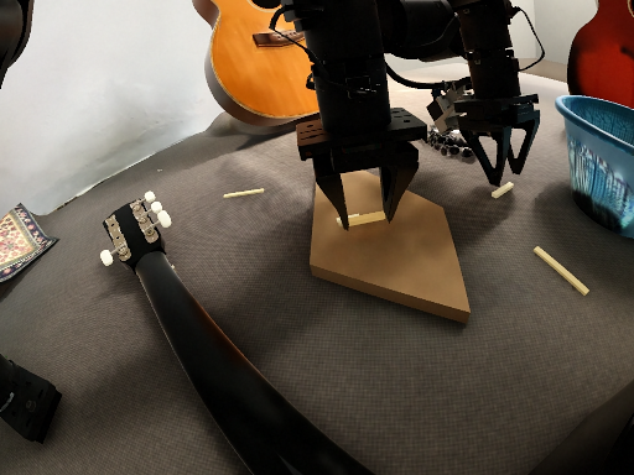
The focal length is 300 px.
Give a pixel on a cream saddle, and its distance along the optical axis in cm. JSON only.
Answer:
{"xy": [554, 265], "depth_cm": 22.0}

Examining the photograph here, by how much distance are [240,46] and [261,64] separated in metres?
0.066

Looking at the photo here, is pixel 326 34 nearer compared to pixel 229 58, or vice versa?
pixel 326 34

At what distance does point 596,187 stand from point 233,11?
2.419 feet

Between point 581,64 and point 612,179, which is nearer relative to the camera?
point 612,179

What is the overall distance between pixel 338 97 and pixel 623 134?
453 millimetres

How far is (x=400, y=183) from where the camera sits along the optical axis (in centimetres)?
23.8

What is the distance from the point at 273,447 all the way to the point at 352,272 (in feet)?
0.512

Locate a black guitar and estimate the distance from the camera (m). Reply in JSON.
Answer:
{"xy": [265, 434], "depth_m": 0.142}

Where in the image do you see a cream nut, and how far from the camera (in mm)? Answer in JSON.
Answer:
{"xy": [365, 218], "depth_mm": 288}

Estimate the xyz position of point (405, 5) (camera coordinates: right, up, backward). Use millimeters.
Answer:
(65, 171, -166)

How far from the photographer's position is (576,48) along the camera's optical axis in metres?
0.363

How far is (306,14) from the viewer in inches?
6.19

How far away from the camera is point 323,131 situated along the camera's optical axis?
0.224 meters

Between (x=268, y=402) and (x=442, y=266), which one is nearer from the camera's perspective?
(x=268, y=402)

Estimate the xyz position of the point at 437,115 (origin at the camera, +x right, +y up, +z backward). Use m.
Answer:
(0.162, 0.164, -0.355)

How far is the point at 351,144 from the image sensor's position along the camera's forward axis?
0.704ft

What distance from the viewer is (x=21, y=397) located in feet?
0.540

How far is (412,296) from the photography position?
22.1cm

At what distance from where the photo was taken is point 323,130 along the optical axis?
227 millimetres
